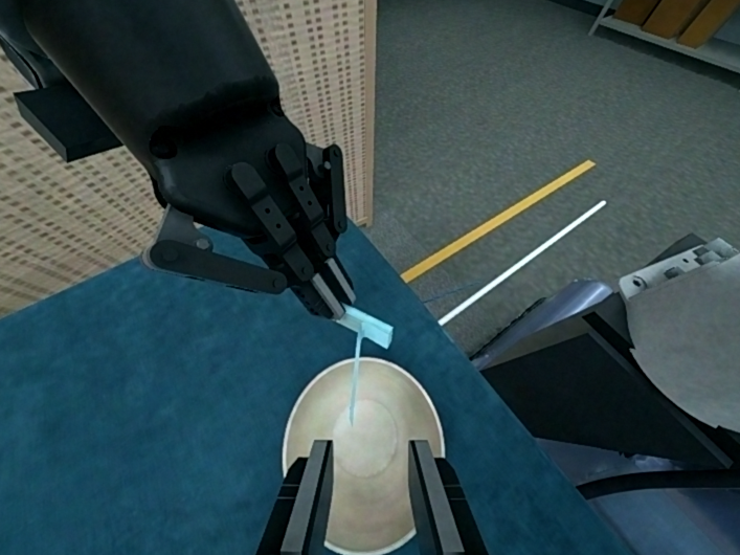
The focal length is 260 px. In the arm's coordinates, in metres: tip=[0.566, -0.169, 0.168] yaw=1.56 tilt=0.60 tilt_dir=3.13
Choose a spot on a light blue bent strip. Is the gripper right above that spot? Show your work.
Light blue bent strip: at (371, 332)
Going straight down, the gripper lands at: (369, 436)
Error right in the image ≈ 0.001 m
Error up in the image ≈ 0.066 m
Image right, in the arm's axes = (cos(yaw), sin(yaw)) = (cos(1.56), sin(1.56)) = (0.011, 1.000)
Image up, in the arm's axes = (-sin(yaw), cos(yaw)) = (-1.000, 0.011)
Move = error right × image right + error up × image up = 0.001 × (0.011, 1.000) + 0.066 × (-1.000, 0.011) = (-0.066, 0.002) m
Target = tip + move = (0.566, -0.169) + (-0.066, 0.002) = (0.500, -0.167) m
Distance to move = √((-0.066)² + 0.002²) = 0.066 m
Lined up (within 0.02 m)? 0.066 ≥ 0.02, so no
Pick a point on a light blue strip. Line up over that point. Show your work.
Light blue strip: at (359, 317)
Going straight down, the gripper lands at: (369, 436)
Error right in the image ≈ -0.007 m
Error up in the image ≈ 0.073 m
Image right, in the arm's axes = (cos(yaw), sin(yaw)) = (cos(1.56), sin(1.56)) = (0.011, 1.000)
Image up, in the arm's axes = (-sin(yaw), cos(yaw)) = (-1.000, 0.011)
Move = error right × image right + error up × image up = -0.007 × (0.011, 1.000) + 0.073 × (-1.000, 0.011) = (-0.073, -0.006) m
Target = tip + move = (0.566, -0.169) + (-0.073, -0.006) = (0.493, -0.175) m
Distance to move = √((-0.073)² + (-0.006)²) = 0.073 m
Already lined up (within 0.02 m)? 0.073 ≥ 0.02, so no
